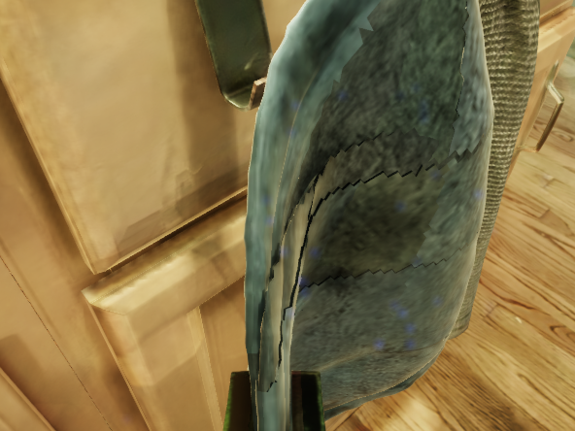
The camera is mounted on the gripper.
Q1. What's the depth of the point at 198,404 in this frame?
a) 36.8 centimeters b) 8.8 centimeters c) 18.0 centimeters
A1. a) 36.8 centimeters

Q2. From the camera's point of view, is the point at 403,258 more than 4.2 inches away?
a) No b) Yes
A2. b) Yes

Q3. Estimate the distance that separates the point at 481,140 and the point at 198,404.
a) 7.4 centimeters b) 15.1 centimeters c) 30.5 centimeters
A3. c) 30.5 centimeters

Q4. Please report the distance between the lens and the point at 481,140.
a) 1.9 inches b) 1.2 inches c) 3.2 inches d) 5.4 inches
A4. d) 5.4 inches

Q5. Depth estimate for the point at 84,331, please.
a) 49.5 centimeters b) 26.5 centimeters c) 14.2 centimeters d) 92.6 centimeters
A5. b) 26.5 centimeters

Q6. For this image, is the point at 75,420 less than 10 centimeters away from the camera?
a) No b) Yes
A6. a) No

